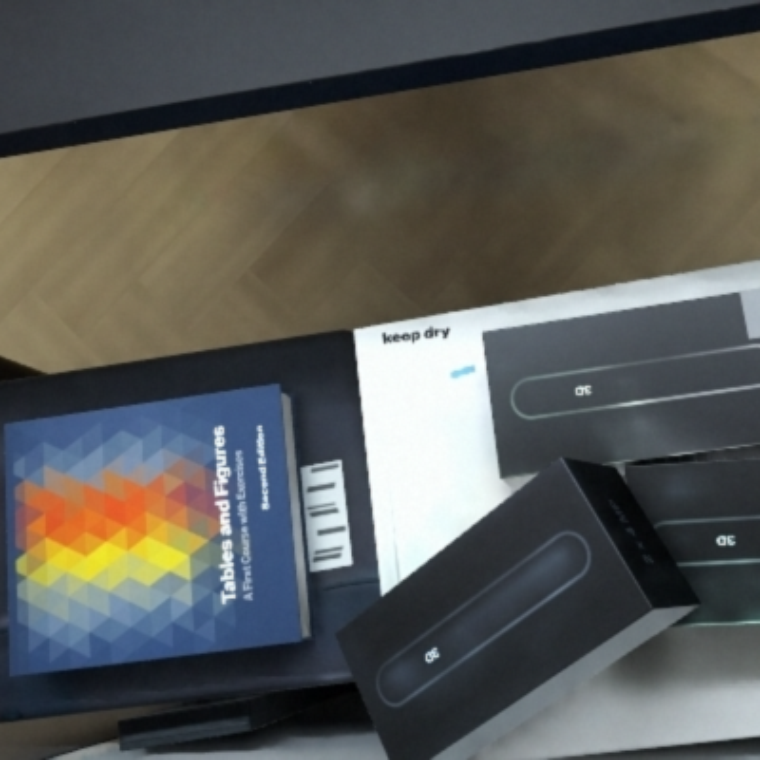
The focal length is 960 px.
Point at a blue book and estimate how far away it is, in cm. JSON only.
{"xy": [164, 563], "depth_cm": 75.8}
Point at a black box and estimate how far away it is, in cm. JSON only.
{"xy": [719, 517], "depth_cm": 59.6}
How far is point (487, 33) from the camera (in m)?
0.55
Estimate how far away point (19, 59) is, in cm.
60.1
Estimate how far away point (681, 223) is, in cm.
128.0
